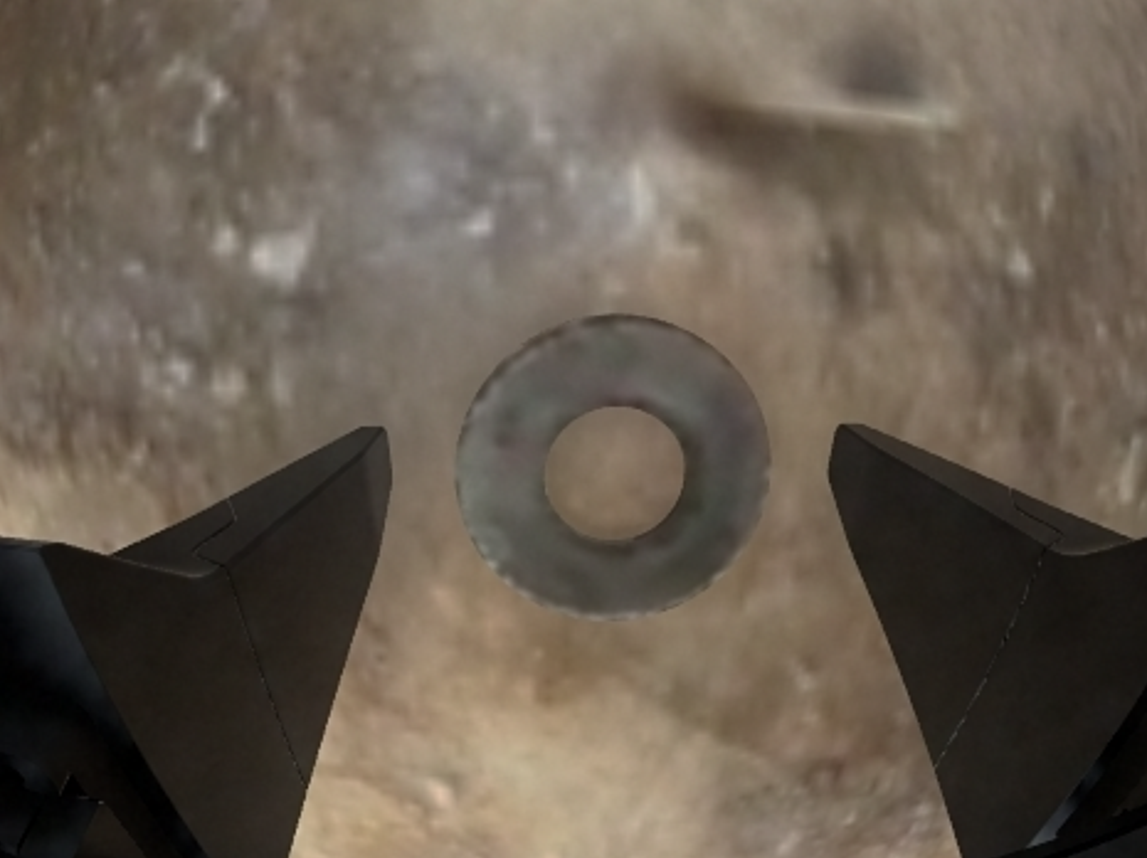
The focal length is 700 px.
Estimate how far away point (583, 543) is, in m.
0.122
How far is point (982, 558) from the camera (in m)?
0.068
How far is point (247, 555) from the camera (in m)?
0.066
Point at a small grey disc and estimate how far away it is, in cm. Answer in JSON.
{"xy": [716, 531], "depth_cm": 12.0}
